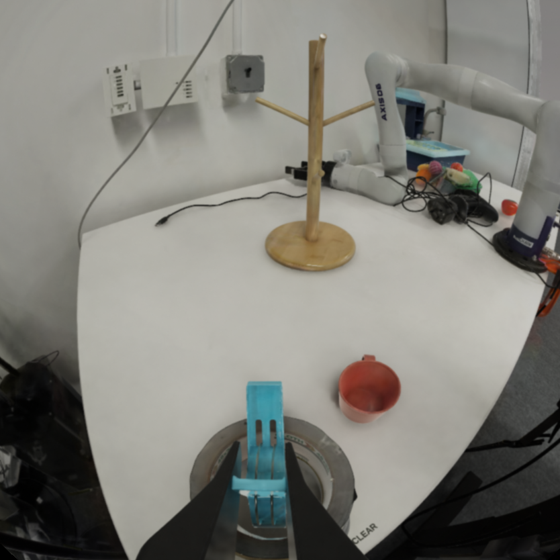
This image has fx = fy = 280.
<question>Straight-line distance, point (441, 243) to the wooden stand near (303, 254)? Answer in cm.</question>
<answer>30</answer>
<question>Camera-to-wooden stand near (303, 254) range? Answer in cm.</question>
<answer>45</answer>
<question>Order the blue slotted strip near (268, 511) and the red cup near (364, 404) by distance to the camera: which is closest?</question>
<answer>blue slotted strip</answer>
